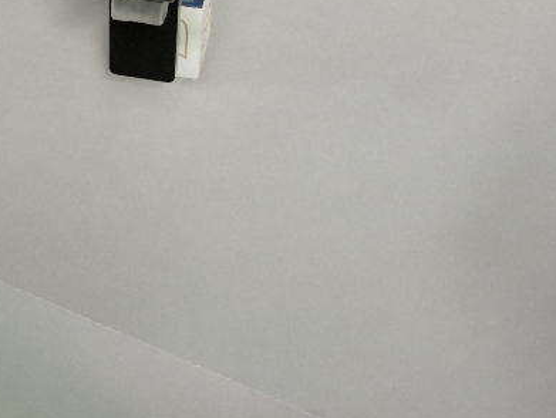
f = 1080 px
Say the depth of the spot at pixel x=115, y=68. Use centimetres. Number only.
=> 35.6
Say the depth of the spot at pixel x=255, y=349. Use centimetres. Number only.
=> 29.3
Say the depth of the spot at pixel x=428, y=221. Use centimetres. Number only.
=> 33.9
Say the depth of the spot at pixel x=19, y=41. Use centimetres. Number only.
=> 38.8
